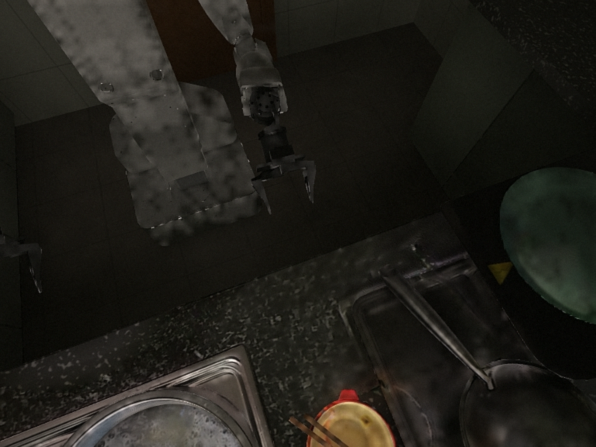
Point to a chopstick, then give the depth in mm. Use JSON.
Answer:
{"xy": [327, 433], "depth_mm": 455}

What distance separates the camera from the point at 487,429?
1.476 ft

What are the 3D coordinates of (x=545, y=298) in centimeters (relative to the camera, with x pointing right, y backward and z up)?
(38.4, -51.1, -11.6)

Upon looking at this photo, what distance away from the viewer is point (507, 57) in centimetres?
100.2

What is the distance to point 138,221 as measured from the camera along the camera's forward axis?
1290 millimetres

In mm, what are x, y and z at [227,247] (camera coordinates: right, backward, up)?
(-321, -1502, -108)

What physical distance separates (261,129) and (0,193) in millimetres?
1198

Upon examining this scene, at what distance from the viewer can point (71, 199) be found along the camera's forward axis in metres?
1.602

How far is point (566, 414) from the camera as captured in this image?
422mm

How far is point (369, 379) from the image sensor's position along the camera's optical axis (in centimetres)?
55.3

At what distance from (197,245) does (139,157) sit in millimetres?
446

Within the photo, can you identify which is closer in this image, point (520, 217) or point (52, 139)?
point (520, 217)

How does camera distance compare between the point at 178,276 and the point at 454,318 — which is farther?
the point at 178,276

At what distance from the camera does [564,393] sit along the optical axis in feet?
1.457

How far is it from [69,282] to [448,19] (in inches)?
93.86

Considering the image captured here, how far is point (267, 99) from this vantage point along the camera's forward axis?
0.648 metres

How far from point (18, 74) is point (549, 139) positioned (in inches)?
86.99

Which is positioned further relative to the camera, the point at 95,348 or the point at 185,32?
the point at 185,32
